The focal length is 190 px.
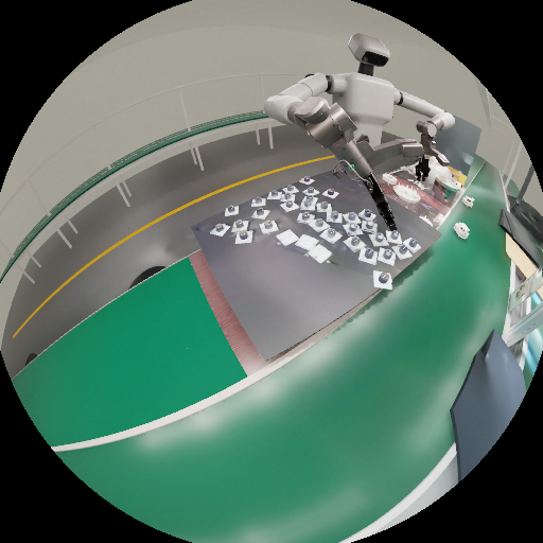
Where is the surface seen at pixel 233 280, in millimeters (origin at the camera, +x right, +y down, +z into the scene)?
(-80, 19, 408)

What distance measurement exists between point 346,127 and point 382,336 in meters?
0.411

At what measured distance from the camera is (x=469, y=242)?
480 millimetres

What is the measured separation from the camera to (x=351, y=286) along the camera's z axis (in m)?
0.366

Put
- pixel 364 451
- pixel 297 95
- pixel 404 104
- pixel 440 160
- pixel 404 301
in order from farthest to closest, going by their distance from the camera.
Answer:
1. pixel 404 104
2. pixel 440 160
3. pixel 297 95
4. pixel 404 301
5. pixel 364 451

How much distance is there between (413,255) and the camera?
39.3cm

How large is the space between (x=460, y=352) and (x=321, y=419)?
367mm

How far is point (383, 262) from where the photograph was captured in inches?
15.48

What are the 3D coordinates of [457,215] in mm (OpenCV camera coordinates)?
(868, -260, 584)

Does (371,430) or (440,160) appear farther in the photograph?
(440,160)

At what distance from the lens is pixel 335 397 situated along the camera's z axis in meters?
0.287

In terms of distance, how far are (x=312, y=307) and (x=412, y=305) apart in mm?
261

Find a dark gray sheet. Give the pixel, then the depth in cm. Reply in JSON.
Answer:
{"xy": [260, 278], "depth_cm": 40.3}

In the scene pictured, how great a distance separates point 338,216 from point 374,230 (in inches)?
4.18

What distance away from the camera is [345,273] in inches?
15.28

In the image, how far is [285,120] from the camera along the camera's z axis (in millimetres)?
398

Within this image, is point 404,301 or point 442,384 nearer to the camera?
point 442,384

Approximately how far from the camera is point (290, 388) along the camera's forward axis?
0.307 metres
